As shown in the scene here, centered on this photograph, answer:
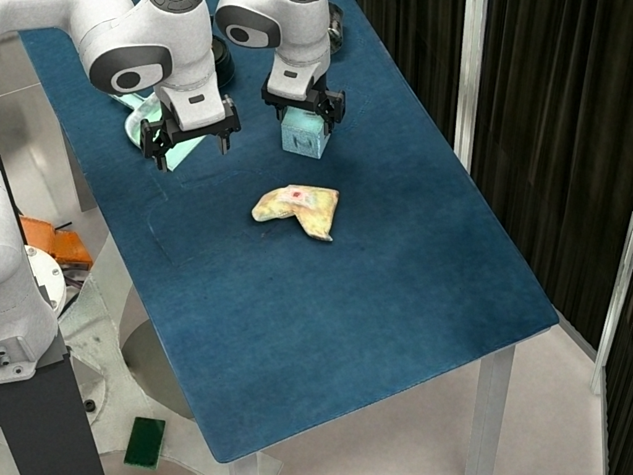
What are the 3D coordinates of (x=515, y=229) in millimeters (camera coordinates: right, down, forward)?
(412, -16, 3103)

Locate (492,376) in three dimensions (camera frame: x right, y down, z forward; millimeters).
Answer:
(301, 237, 2551)

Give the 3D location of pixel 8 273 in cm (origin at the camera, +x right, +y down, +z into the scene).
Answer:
(-42.6, 4.9, 206.6)

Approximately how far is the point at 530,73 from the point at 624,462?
728 millimetres

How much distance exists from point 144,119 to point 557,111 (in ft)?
2.961

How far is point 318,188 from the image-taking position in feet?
8.310

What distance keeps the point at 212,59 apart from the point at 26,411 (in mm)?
755

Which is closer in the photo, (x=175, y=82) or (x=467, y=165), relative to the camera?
(x=175, y=82)

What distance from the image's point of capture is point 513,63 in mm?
2767

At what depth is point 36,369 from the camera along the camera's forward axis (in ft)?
7.714

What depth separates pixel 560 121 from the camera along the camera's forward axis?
273.0 cm

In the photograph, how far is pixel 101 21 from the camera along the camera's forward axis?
196.5 centimetres

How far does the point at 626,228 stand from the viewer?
8.912 ft

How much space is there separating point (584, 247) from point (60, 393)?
3.470 ft

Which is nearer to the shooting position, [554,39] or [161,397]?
[554,39]

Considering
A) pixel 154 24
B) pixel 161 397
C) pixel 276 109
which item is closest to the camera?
pixel 154 24

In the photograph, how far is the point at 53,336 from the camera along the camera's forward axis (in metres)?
2.380

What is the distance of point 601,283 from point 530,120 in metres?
0.353

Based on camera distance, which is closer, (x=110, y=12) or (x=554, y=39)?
(x=110, y=12)

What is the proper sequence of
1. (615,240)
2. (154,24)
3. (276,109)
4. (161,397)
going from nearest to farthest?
1. (154,24)
2. (276,109)
3. (615,240)
4. (161,397)

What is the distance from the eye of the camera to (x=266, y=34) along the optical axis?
233.6 centimetres

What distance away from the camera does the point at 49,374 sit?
240.5 cm

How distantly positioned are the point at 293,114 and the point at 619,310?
0.777 m
